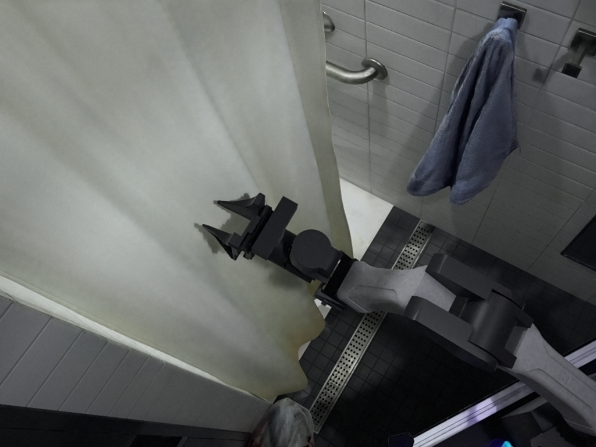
Give me the range from the camera to the blue grey towel at (475, 111). Reply in plain English. Answer: The picture puts the blue grey towel at (475, 111) at a depth of 126.2 cm.
Going by depth from the camera, is the spot at (93, 142) the nearer one relative to the spot at (520, 401)? Answer: yes
nearer the camera? the spot at (320, 3) or the spot at (227, 364)
Reply in plain English. Answer: Out of the spot at (320, 3) and the spot at (227, 364), closest to the camera is the spot at (320, 3).
